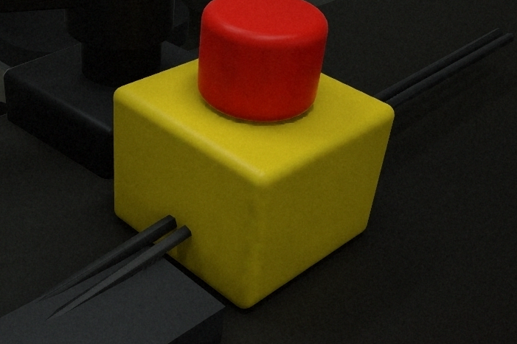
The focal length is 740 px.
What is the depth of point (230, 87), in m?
0.228
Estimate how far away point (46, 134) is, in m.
0.316
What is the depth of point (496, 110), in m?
0.372
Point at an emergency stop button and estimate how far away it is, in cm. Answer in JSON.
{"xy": [208, 162], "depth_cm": 22.4}
